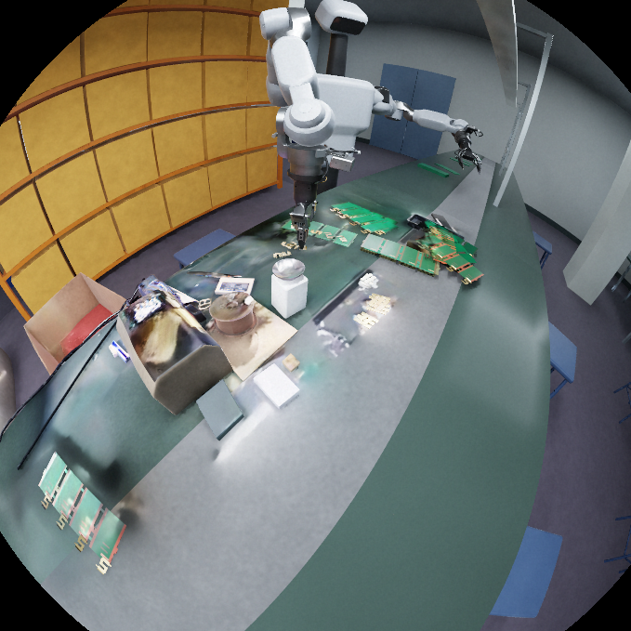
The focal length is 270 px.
estimated depth of the reddish-brown round container at pixel (x=242, y=315) (cm): 41.0
larger camera distance the blue-grey box at pixel (x=219, y=402) or pixel (x=123, y=223): pixel (x=123, y=223)
depth of pixel (x=206, y=124) (cm): 160.1
